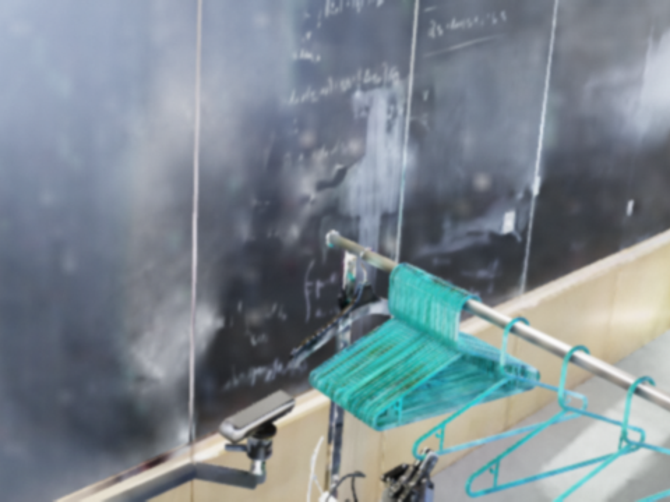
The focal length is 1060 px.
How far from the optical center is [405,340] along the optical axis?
2.079 m

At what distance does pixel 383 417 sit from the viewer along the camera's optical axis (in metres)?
1.970

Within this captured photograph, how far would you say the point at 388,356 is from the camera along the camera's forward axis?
2052mm

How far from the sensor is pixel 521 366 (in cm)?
210.1

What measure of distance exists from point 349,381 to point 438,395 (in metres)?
0.187

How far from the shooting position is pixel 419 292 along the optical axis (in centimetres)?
205.1

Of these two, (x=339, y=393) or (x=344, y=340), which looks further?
(x=344, y=340)

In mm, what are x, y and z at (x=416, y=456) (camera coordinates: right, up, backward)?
(139, -352, -1816)

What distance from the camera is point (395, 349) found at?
2.061m

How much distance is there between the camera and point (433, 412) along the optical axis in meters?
2.006

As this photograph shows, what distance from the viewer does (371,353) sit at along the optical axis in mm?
2074

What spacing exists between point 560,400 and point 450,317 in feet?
0.970

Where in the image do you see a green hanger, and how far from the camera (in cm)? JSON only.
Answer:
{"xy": [621, 451], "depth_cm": 166.2}

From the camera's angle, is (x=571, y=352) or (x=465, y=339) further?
(x=465, y=339)

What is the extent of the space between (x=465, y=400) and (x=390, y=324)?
21.8cm

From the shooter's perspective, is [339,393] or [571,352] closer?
[571,352]

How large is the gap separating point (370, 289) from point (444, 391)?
293 millimetres

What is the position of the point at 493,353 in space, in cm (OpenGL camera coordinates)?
(31.3, -20.3, -210.5)
